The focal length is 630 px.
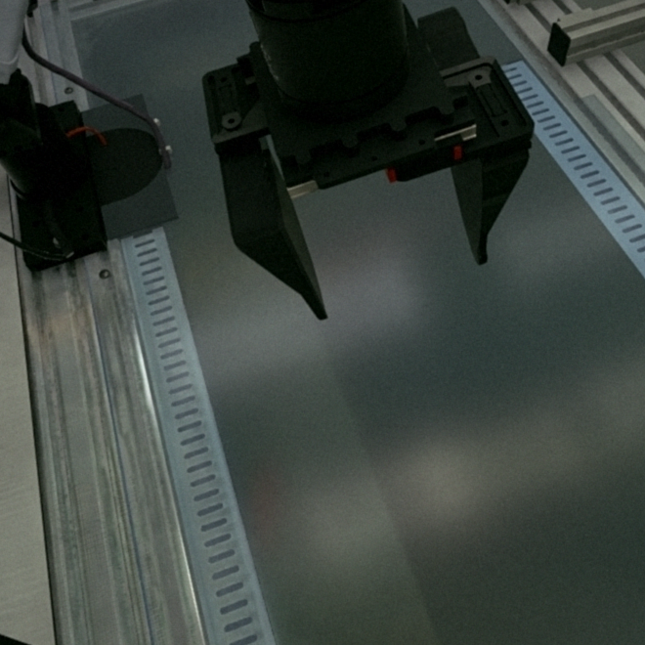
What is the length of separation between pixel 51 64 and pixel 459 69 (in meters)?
0.457

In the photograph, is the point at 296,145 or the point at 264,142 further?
the point at 264,142

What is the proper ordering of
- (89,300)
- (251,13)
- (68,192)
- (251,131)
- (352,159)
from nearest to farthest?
1. (251,13)
2. (352,159)
3. (251,131)
4. (89,300)
5. (68,192)

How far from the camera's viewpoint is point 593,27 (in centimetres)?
60.1

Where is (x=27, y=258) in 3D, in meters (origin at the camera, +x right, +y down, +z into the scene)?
(-0.252, -0.055, 0.551)

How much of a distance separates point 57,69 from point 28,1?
5.37 inches

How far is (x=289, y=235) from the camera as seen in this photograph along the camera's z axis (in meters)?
0.277

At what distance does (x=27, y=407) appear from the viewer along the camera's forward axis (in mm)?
489

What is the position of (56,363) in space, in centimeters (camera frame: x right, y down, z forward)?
(-21.0, 3.2, 50.5)

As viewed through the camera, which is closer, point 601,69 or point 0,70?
point 0,70

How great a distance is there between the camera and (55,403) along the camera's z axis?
1.630ft

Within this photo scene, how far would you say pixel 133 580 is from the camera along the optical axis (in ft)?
1.344

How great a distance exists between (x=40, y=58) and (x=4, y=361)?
0.277 meters

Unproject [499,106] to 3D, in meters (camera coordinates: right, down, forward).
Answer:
(0.075, -0.091, 0.266)

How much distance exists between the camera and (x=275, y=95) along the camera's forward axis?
0.276m

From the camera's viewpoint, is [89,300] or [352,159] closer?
[352,159]

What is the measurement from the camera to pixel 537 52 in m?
0.648

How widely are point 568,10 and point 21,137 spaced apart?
560 mm

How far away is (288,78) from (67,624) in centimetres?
35.7

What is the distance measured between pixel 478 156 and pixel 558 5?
54.2 centimetres

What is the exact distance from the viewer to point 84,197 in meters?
0.581

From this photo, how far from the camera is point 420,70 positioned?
0.263 metres

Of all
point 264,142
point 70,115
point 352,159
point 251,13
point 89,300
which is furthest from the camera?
point 70,115
